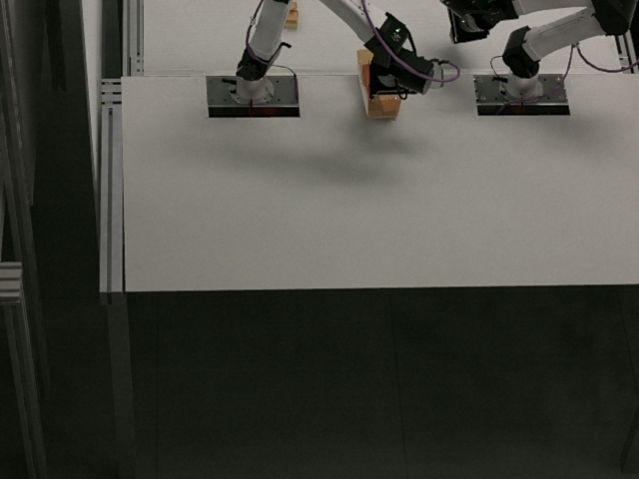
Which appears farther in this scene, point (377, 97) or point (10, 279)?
point (377, 97)

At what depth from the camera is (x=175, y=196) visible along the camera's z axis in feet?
12.260

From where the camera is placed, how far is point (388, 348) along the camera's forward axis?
4462 mm

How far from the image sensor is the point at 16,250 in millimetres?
3859

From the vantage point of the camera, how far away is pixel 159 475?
419.4 centimetres

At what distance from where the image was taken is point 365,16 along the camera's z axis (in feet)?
11.762

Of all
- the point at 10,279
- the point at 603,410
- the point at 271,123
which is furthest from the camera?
the point at 603,410

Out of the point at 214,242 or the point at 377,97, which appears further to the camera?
the point at 377,97

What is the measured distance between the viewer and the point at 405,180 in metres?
3.798

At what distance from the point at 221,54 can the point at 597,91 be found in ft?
2.827

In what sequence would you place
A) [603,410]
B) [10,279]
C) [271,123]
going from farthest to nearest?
[603,410] > [271,123] > [10,279]

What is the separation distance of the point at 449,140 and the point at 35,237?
130.0cm

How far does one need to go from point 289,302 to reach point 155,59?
83.7cm

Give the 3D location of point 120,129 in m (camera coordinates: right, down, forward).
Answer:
(-0.436, -0.242, 3.852)

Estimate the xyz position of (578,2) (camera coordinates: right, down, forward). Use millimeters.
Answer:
(547, -500, 3712)

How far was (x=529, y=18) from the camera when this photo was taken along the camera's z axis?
4.153 m

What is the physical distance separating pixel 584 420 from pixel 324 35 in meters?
1.156

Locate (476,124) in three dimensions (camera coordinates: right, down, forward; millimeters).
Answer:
(350, -256, 3913)

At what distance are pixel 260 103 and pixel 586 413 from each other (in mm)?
1173

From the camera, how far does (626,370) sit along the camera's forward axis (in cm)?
445.6

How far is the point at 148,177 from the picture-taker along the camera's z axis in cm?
376.7

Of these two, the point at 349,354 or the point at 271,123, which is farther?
the point at 349,354

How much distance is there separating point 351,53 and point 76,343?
3.423 ft
